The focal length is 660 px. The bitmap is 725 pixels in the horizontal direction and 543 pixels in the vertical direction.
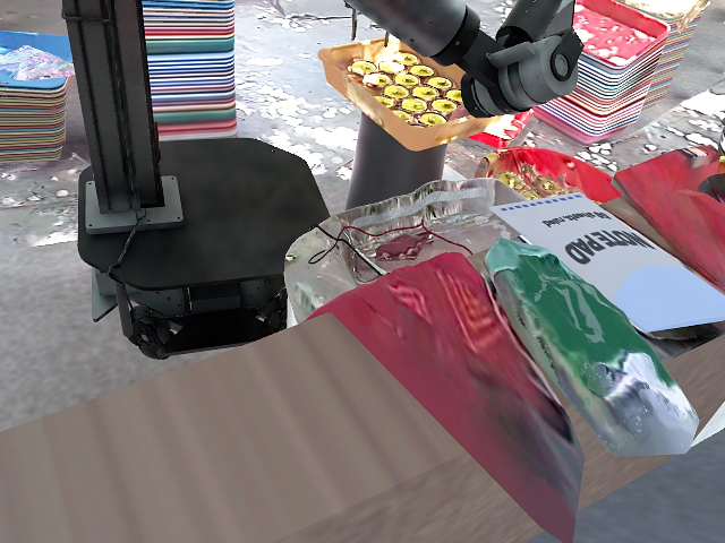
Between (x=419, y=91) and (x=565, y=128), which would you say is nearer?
(x=419, y=91)

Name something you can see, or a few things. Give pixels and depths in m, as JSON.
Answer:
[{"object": "green pack", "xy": [613, 387], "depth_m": 0.588}, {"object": "dark red cloth", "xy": [443, 304], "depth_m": 0.673}]

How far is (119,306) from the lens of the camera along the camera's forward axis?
1.317 m

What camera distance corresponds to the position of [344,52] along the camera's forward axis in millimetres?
1678

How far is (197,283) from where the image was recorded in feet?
4.111

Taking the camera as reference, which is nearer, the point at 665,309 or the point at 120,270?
the point at 665,309

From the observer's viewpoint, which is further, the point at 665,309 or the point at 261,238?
the point at 261,238

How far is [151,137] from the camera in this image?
1.237 metres

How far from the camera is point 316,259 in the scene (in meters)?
1.057

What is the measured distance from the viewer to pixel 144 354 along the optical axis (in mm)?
1487

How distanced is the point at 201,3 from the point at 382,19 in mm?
1199

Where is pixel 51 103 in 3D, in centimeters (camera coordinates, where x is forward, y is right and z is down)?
(181.8, -86.1, -46.6)

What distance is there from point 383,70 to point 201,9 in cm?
55.8

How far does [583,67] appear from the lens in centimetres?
238.0

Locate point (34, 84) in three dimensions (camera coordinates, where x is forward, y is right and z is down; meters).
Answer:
(1.763, -0.880, -0.503)

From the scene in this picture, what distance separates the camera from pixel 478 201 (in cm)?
130.8

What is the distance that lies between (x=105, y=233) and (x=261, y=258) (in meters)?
0.318

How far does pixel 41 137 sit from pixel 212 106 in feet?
1.674
